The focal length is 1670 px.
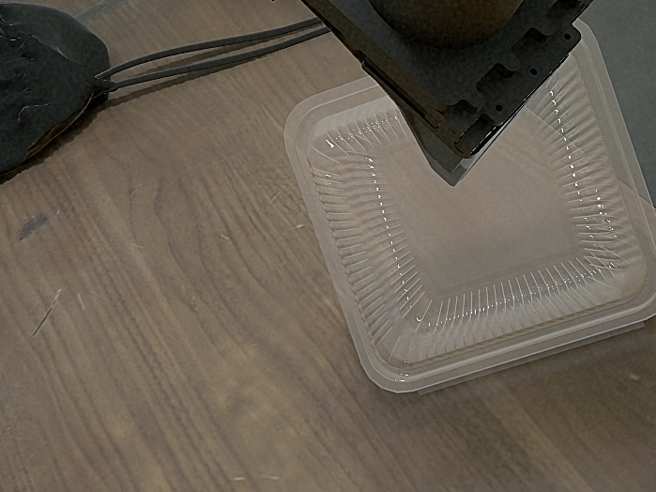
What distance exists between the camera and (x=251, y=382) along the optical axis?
2.560 feet

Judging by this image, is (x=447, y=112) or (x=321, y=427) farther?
(x=321, y=427)

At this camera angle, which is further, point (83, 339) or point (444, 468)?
point (83, 339)

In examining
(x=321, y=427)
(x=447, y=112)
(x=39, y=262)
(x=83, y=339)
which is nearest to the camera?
(x=447, y=112)

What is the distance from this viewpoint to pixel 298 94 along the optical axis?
997 millimetres

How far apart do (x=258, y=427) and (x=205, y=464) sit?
0.094 feet

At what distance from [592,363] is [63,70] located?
1.628ft

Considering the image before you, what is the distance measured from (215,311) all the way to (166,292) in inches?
1.76

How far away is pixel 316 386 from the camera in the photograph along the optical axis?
0.76 m

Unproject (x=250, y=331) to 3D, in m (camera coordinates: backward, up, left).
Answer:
(-0.815, -0.042, 0.038)

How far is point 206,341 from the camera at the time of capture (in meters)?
0.82

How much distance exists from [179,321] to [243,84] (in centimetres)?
23.7

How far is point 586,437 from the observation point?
0.66 metres

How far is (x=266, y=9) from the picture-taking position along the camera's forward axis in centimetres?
111.5

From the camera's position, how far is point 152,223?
0.94m

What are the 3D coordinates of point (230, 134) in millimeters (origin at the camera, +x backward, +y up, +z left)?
(-991, 66, 58)

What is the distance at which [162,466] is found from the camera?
0.76 m

